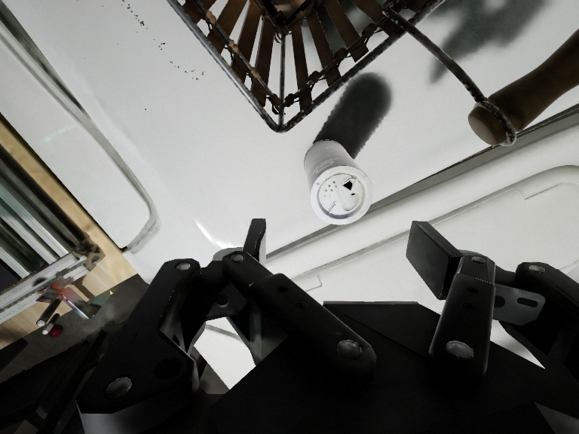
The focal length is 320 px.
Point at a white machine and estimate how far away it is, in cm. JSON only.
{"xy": [29, 85], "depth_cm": 28.5}
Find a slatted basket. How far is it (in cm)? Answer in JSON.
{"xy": [516, 105], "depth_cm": 12.7}
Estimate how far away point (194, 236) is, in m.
0.314
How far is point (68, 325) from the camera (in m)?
1.519
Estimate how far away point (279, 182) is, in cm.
29.3
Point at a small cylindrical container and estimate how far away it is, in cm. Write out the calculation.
Location: (338, 206)
Edge pixels: (310, 202), (357, 164)
Size in pixels = √((357 - 310)² + (202 - 164)²) = 60 px
Real size ≈ 4.0 cm
Depth = focal length · real size / size in pixels = 320 · 4.0 / 60 = 21.3 cm
